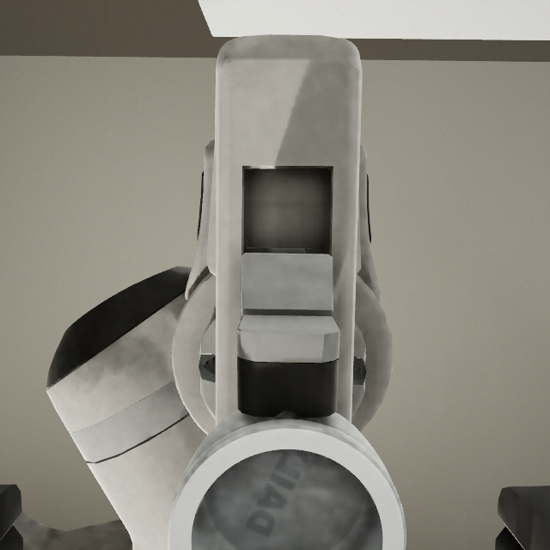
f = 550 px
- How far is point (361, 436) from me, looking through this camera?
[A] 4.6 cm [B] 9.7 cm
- B
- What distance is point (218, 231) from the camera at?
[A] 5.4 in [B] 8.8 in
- A
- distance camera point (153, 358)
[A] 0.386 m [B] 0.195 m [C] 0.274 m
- C
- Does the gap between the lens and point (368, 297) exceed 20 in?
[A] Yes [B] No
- B
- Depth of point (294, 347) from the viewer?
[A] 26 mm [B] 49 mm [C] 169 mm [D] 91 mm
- D
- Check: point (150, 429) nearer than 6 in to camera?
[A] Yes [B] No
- B
